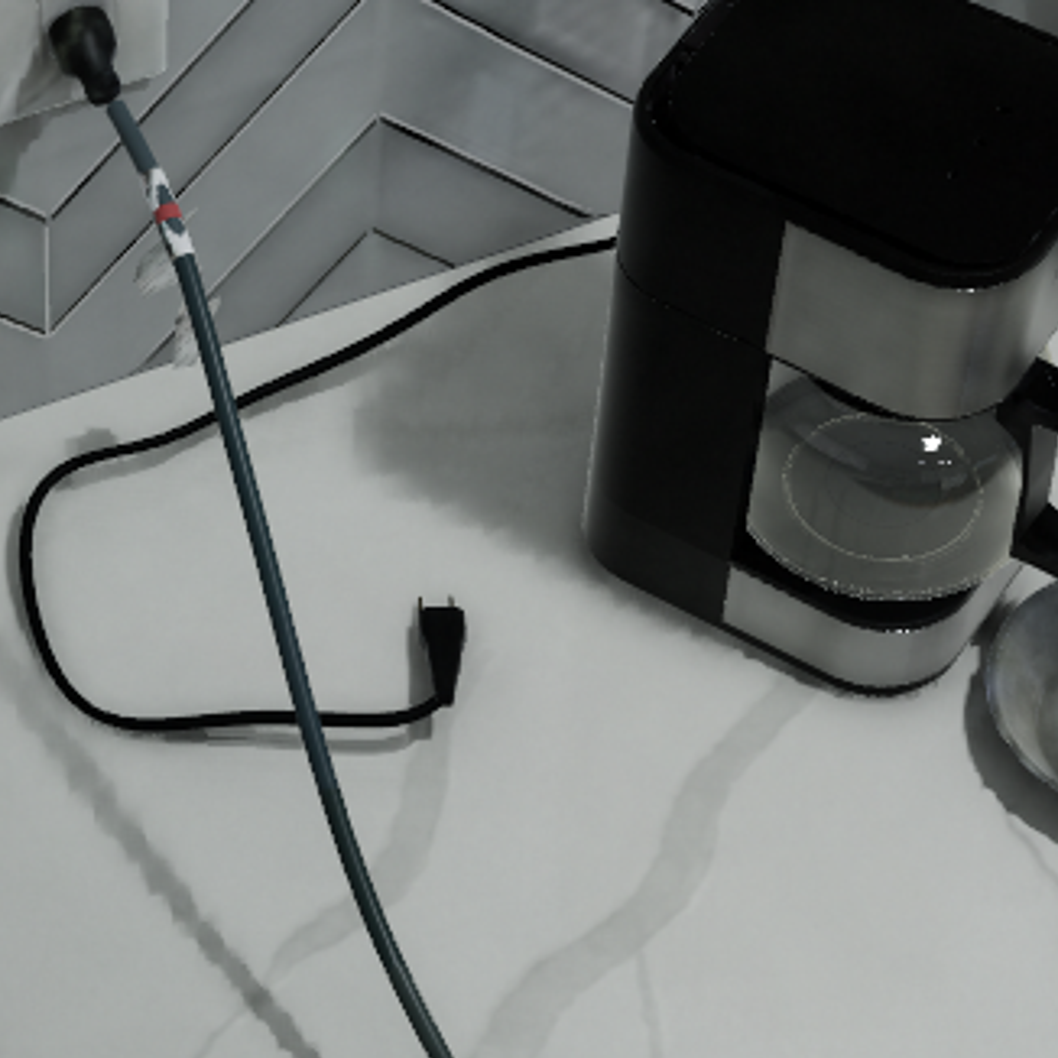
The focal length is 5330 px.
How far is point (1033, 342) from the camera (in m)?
2.02
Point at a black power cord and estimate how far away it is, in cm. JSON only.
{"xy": [53, 670], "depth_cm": 213.7}
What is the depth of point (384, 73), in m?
2.18
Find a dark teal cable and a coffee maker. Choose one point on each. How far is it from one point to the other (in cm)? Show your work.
Dark teal cable: at (254, 517), depth ≈ 198.8 cm
Coffee maker: at (770, 134), depth ≈ 199.3 cm
Difference in the image plane ≈ 24.0 cm
Depth difference = 199.3 - 198.8 = 0.5 cm
Distance = √(difference in the image plane² + depth difference²) = √(24.0² + 0.5²) = 24.0 cm
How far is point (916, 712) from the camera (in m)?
2.15
